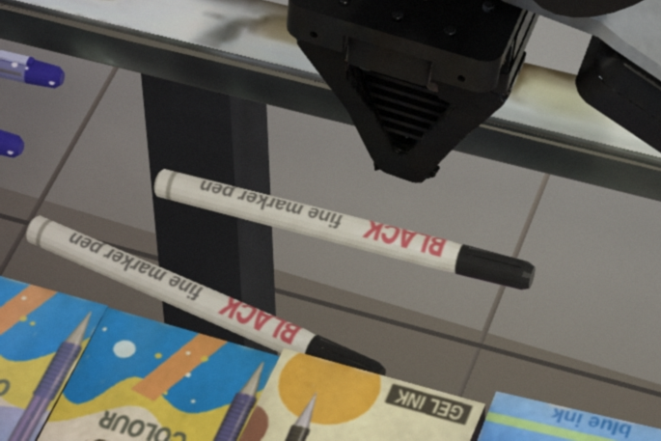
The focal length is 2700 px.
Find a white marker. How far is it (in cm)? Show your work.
Pixel: (383, 240)
Edges: (155, 180), (456, 258)
Size in pixels = sqrt((456 - 155)**2 + (258 - 180)**2) = 311 px
Real size ~ 10.7 cm
Distance from the camera = focal length * real size / size in pixels = 2700 * 10.7 / 311 = 92.9 cm
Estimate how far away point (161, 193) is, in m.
0.91
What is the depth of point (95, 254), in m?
0.89
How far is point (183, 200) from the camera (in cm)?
91.3
